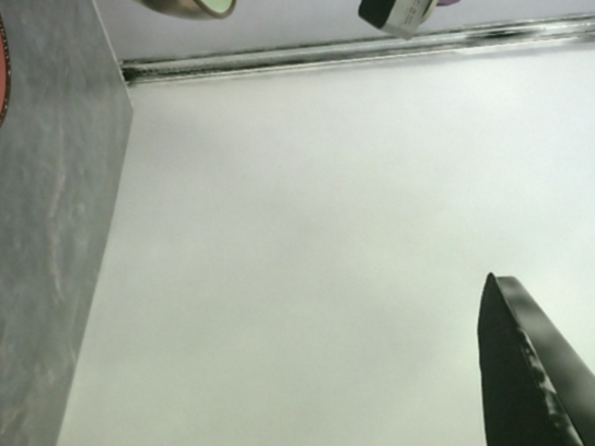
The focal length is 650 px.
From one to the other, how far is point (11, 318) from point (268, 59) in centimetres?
49.4

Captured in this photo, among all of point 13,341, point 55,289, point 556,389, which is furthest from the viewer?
point 55,289

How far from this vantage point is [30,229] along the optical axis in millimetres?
552

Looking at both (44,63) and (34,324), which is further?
(44,63)

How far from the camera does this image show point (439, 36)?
2.790 feet

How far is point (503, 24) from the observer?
854 millimetres

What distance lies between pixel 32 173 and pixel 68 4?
8.47 inches

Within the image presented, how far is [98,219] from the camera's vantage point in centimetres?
70.8

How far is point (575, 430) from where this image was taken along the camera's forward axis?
0.075 metres

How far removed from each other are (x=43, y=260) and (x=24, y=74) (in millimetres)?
161

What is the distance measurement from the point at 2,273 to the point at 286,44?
1.672 feet

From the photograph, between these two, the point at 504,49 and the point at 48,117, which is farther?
the point at 504,49

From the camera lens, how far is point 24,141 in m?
0.556

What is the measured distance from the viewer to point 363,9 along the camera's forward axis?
43.9cm

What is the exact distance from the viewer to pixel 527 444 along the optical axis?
0.086 metres

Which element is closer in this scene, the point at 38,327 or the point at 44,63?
the point at 38,327

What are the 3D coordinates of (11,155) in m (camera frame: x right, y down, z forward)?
(-0.230, -0.054, 0.532)

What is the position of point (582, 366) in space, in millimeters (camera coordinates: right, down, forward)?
(37, 19, 85)

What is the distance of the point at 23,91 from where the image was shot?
562mm

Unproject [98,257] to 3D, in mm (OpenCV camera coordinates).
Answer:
(-210, 36, 698)

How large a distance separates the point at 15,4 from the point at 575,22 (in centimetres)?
66.9

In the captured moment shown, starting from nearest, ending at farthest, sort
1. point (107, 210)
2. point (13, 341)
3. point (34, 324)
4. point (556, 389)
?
1. point (556, 389)
2. point (13, 341)
3. point (34, 324)
4. point (107, 210)
